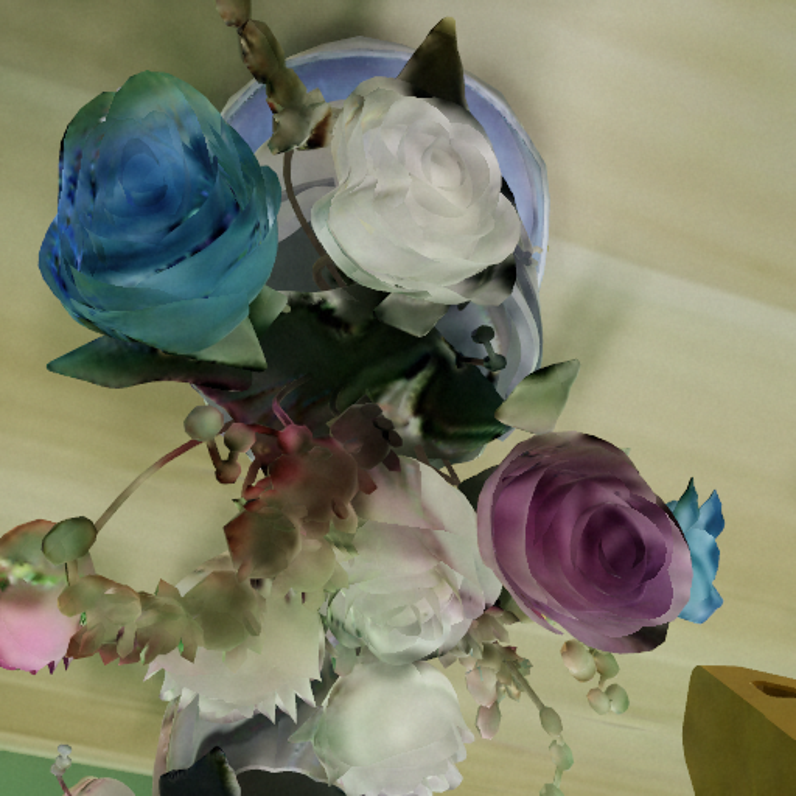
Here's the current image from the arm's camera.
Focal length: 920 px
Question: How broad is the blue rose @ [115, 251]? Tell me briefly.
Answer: Best guess: 0.034 metres.

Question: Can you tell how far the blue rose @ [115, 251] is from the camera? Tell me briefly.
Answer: It's 0.130 metres away.

